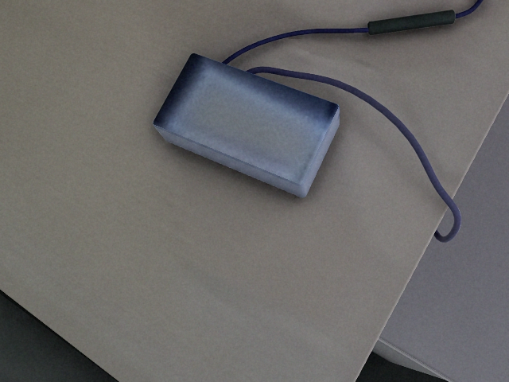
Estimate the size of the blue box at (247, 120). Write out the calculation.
Real span: about 10.9 cm
Edges: (171, 89), (325, 153)
Apparent span = sqrt((325 - 171)^2 + (153 - 89)^2) = 167 px
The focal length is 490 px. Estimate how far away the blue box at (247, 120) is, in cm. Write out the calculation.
Depth = focal length * real span / apparent span = 490 * 10.9 / 167 = 32.0 cm
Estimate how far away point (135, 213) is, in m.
0.33
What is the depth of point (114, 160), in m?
0.35
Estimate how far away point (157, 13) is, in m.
0.38
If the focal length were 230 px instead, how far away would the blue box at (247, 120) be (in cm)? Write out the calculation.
Depth = focal length * real span / apparent span = 230 * 10.9 / 167 = 15.0 cm
